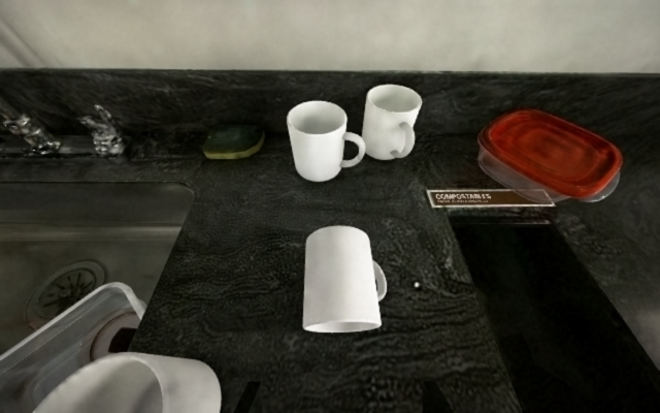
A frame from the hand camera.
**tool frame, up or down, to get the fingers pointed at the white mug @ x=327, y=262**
You'd move up.

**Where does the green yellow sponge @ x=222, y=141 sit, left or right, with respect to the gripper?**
The green yellow sponge @ x=222, y=141? left.

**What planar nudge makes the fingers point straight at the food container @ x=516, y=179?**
10.0 inches to the right and 5.7 inches up.

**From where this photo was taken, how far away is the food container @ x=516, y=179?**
It's about 12.3 inches away.

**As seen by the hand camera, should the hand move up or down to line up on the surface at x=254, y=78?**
Move the hand up.

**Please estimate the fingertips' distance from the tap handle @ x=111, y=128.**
The gap is 15.6 inches.

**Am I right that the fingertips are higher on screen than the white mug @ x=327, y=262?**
No.

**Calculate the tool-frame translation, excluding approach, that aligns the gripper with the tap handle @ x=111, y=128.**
Shift 11.6 inches to the left and 8.3 inches up.

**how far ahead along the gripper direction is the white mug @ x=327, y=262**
2.6 inches more.

